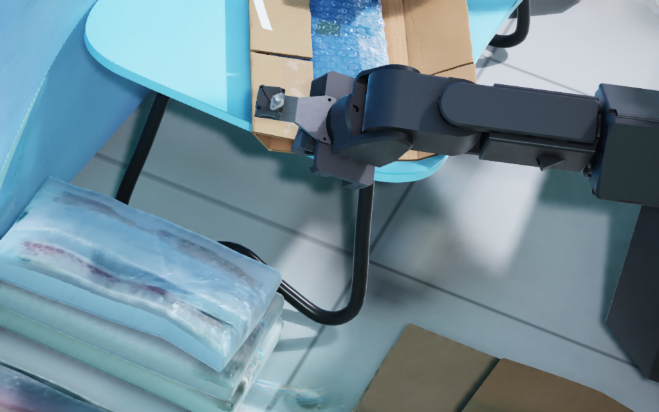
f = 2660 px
Prompt: distance from the spot at [582, 146] to the wrapped parcel seen at [199, 288]?
Response: Approx. 0.45 m.

Prompt: distance from the spot at [118, 213] to the spot at [426, 264]?
Response: Approx. 0.37 m.

Prompt: distance from the spot at [33, 356] to the spot at [228, 288]?
Response: Approx. 0.22 m.

